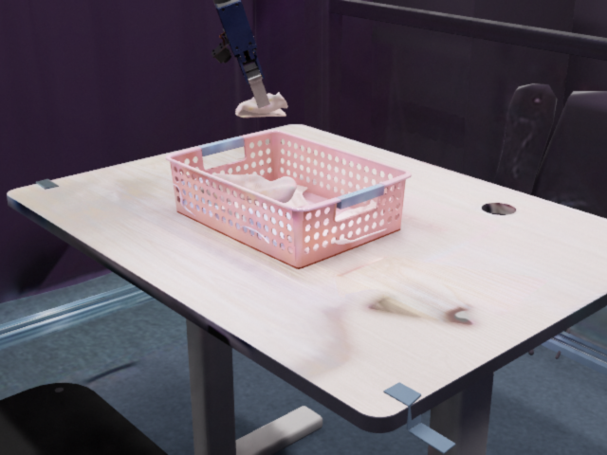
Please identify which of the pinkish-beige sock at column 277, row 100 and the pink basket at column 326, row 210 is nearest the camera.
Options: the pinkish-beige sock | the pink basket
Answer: the pink basket
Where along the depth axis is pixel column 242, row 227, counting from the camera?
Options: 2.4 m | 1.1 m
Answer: 1.1 m
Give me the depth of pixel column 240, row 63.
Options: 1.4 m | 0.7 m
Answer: 1.4 m
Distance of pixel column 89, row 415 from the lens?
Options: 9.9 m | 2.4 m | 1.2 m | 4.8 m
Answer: 1.2 m
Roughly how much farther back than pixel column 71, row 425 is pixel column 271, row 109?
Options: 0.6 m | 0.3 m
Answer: 0.3 m
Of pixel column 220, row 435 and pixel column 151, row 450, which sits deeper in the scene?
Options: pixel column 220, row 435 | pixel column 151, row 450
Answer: pixel column 220, row 435
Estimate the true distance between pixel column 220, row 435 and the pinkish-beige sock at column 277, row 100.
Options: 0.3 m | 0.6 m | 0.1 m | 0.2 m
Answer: 0.6 m
